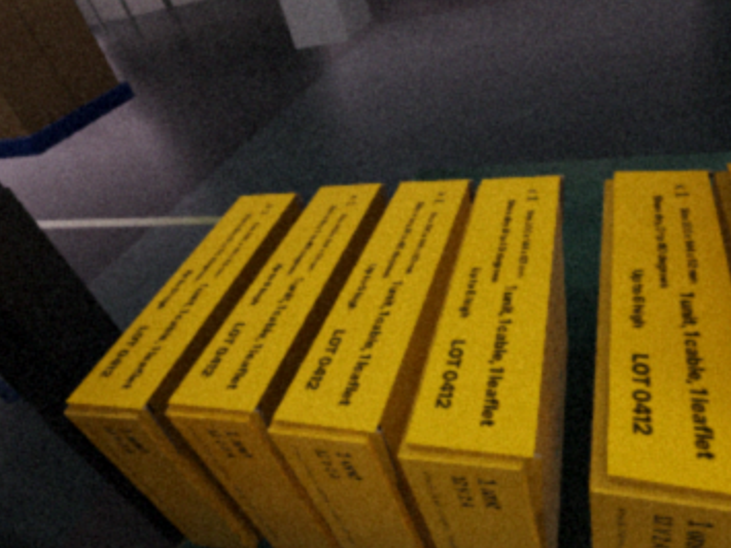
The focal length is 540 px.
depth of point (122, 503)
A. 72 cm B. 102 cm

B

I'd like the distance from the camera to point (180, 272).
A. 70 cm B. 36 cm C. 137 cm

B

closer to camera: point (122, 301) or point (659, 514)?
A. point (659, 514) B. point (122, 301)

A

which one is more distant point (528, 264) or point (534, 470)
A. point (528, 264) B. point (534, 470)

A

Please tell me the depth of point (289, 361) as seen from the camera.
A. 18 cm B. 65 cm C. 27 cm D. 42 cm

C

